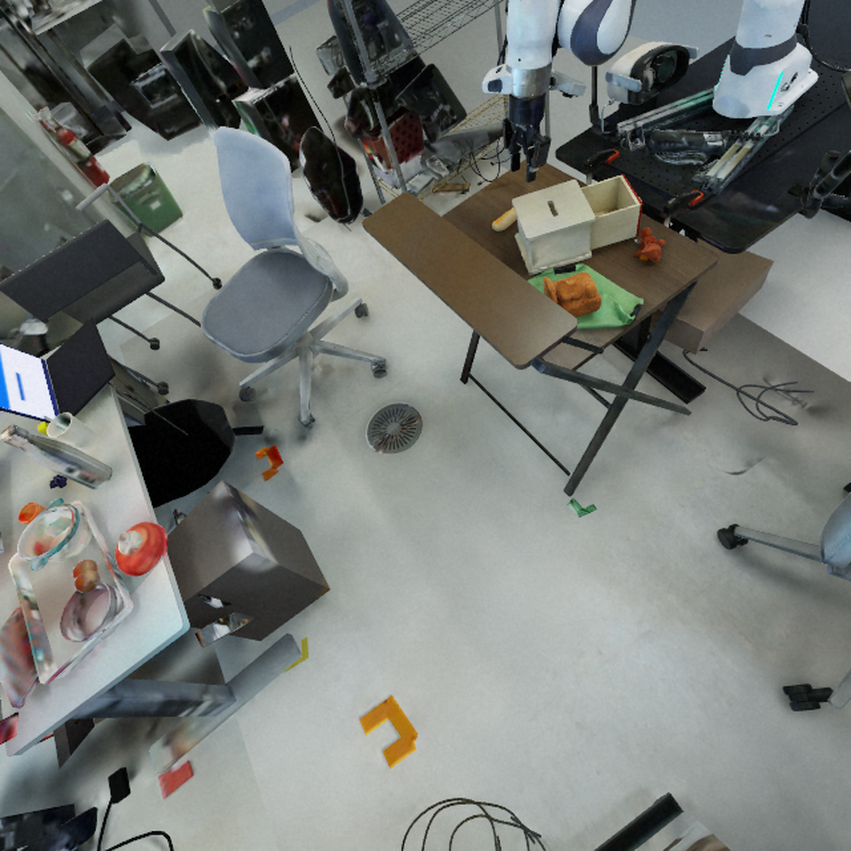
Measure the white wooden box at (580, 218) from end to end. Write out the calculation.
True span ≈ 29.3 cm
Endpoints: (516, 238), (641, 200)
Span in pixels = √((641 − 516)² + (238 − 200)²) = 131 px
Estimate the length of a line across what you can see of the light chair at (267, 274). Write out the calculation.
True span ≈ 51.7 cm
Endpoints: (203, 309), (321, 246)
Span in pixels = √((321 − 203)² + (309 − 246)²) = 134 px
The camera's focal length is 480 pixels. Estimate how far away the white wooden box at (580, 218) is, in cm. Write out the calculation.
Depth = focal length × true span / span in pixels = 480 × 29.3 / 131 = 107.4 cm
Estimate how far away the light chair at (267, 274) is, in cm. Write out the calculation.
Depth = focal length × true span / span in pixels = 480 × 51.7 / 134 = 185.2 cm
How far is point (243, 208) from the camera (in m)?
1.719
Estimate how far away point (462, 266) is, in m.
1.049
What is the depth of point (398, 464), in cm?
180.5
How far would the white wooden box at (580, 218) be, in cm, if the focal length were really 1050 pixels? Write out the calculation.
Depth = focal length × true span / span in pixels = 1050 × 29.3 / 131 = 234.8 cm
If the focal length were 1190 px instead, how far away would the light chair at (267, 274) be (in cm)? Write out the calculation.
Depth = focal length × true span / span in pixels = 1190 × 51.7 / 134 = 459.1 cm
